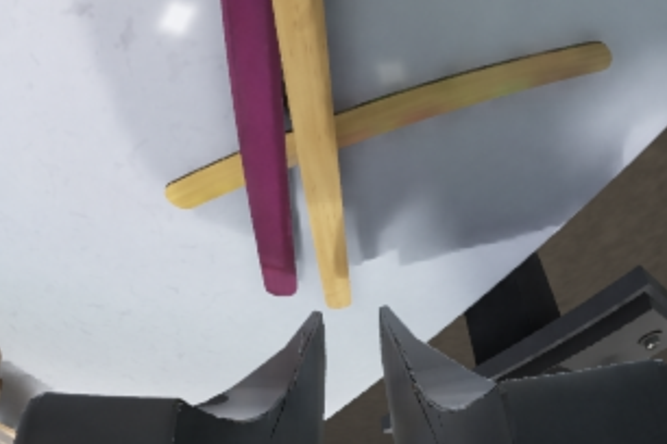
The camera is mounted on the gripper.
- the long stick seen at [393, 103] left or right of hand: Right.
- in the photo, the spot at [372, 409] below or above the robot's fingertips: Below.
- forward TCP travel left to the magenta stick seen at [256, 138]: 16 mm.
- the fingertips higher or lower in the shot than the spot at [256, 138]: Lower.
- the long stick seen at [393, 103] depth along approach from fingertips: 19 mm.
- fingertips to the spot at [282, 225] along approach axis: 16 mm.
